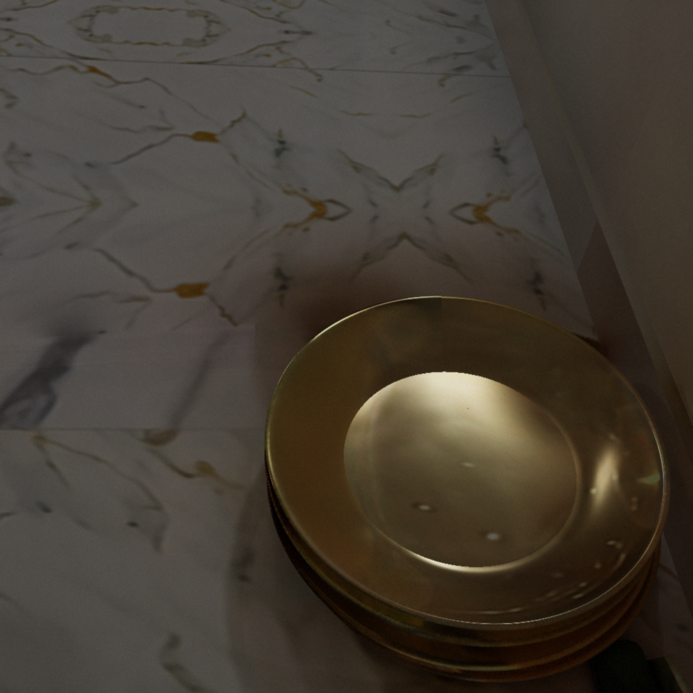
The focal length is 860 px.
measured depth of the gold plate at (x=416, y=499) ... 26in
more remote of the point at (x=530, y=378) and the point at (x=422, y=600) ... the point at (x=530, y=378)
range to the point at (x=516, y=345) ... 30in
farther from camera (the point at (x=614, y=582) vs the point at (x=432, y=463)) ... the point at (x=432, y=463)
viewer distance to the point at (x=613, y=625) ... 25in
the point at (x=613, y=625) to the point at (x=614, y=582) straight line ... 3in
